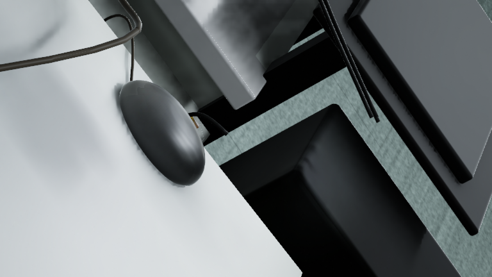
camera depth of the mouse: 5 feet
